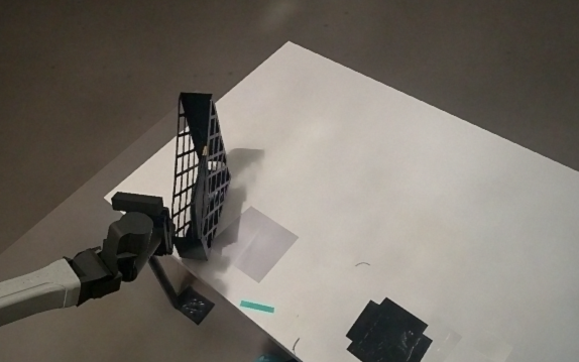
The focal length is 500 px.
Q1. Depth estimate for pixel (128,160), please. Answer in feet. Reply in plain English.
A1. 7.7 feet, roughly.

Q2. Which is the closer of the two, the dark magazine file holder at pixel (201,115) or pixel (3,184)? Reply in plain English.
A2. The dark magazine file holder at pixel (201,115) is closest.

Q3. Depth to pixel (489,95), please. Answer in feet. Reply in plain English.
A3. That's 8.1 feet.

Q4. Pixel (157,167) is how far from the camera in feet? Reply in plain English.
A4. About 4.4 feet from the camera.

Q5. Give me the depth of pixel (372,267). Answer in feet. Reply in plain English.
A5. About 3.7 feet from the camera.

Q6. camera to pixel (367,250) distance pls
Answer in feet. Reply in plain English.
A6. It's roughly 3.8 feet from the lens.

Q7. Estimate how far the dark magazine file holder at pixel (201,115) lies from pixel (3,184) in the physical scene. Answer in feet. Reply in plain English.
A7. They're about 5.5 feet apart.

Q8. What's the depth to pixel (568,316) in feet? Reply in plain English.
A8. Close to 3.5 feet.

